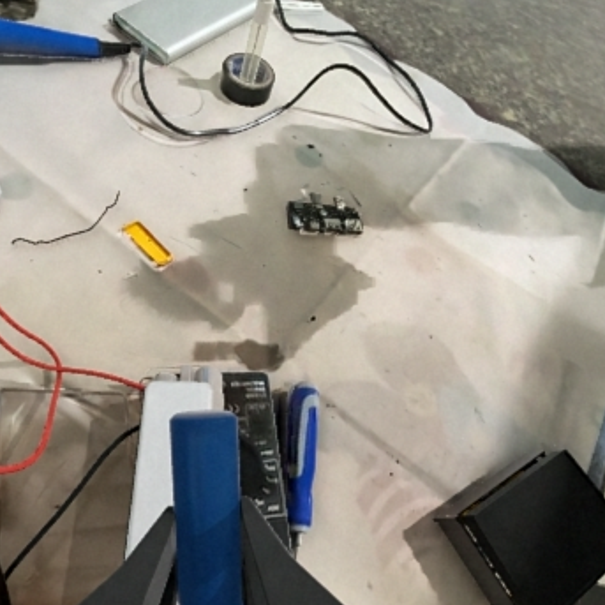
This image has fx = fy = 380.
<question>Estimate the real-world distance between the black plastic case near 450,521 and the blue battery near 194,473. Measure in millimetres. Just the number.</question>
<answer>212</answer>
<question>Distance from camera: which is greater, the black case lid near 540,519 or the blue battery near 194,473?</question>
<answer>black case lid</answer>
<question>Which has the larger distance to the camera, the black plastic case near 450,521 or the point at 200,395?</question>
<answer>black plastic case near 450,521</answer>
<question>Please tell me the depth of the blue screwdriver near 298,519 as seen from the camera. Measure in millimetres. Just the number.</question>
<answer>200</answer>
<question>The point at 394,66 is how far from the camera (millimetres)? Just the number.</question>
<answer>512</answer>
